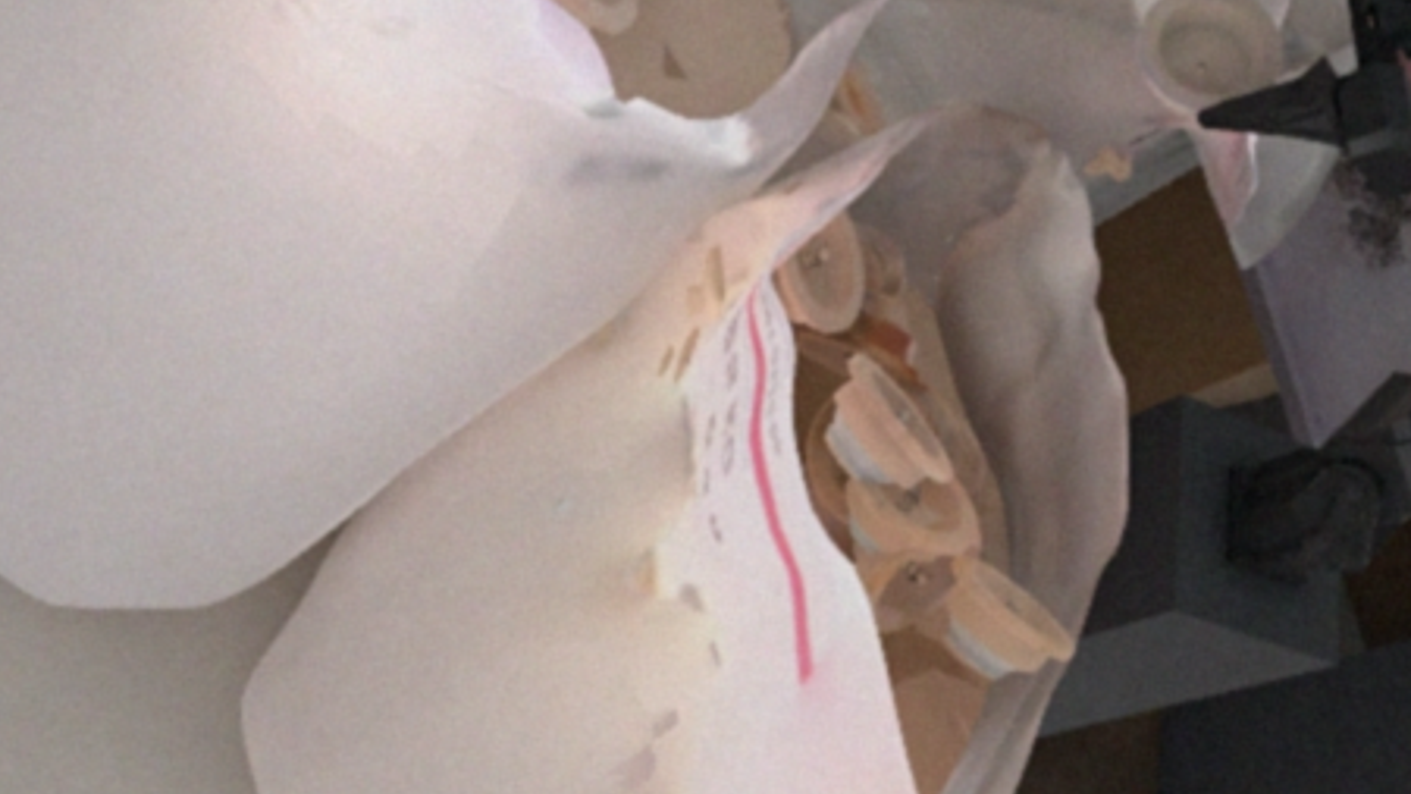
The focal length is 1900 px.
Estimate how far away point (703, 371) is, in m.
0.921
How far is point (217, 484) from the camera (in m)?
1.103
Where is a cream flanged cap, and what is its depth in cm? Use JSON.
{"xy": [1177, 26], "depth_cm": 95.2}
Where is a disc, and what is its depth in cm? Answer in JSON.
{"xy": [914, 453], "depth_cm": 94.0}
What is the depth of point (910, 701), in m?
1.098
